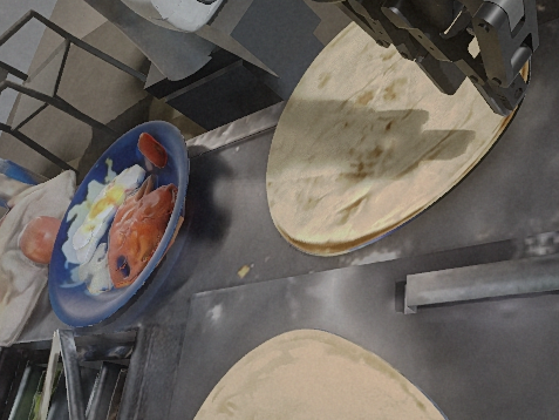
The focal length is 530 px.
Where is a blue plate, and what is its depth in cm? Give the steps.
Location: (63, 300)
Edges: (69, 324), (169, 123)
Apparent size = sqrt((169 - 69)**2 + (324 - 123)**2) = 225 px
True size ~ 23.6 cm
Depth = focal length * true size / apparent size = 530 * 23.6 / 225 = 55.6 cm
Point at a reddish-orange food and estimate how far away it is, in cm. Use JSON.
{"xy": [117, 250], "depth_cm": 57.0}
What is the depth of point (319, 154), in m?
0.46
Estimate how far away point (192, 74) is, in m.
0.65
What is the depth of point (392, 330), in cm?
35.1
